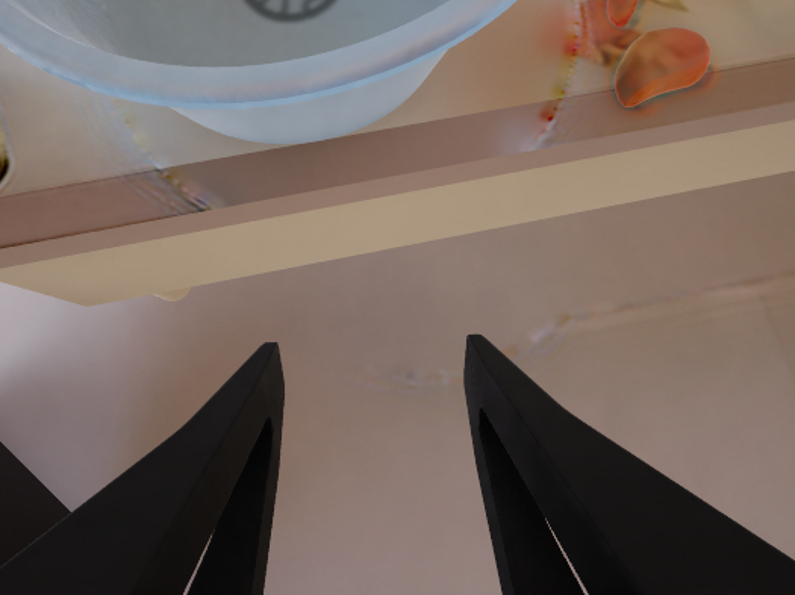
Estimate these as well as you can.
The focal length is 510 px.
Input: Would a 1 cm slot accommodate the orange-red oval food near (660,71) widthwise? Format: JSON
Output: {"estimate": false}
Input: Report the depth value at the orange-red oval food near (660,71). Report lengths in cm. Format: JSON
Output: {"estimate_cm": 29.2}
